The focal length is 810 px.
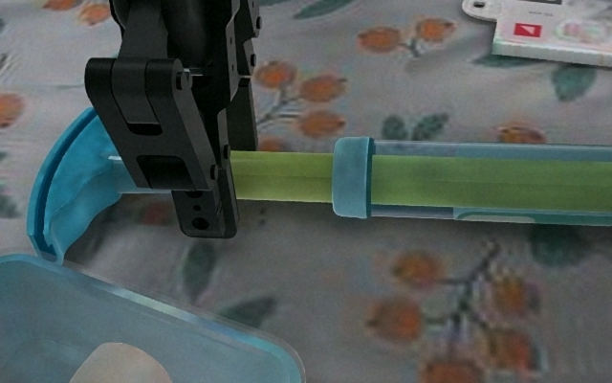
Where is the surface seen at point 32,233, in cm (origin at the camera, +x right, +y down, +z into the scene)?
(-9.9, 1.5, 29.4)

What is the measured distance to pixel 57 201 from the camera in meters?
0.31

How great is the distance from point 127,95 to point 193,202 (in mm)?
78

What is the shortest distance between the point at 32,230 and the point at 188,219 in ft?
0.19

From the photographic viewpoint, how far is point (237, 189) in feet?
1.04

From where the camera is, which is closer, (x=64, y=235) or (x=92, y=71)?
(x=92, y=71)

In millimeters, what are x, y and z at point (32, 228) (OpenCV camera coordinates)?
(-100, 13, 296)

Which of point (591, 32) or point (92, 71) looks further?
point (591, 32)

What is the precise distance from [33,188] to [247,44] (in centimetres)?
9.9

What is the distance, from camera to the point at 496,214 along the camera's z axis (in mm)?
303

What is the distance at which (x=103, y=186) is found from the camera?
1.054 feet

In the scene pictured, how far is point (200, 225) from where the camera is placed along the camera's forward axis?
0.30 meters

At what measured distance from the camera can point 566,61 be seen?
39.5 centimetres

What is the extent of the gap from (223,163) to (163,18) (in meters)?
0.06

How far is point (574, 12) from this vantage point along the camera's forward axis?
41.7cm

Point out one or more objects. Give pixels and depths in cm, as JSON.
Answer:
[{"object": "blue green toy", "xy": [421, 179], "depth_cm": 30.0}]

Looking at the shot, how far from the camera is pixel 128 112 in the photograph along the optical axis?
0.23 meters

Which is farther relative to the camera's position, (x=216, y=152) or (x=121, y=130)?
(x=216, y=152)
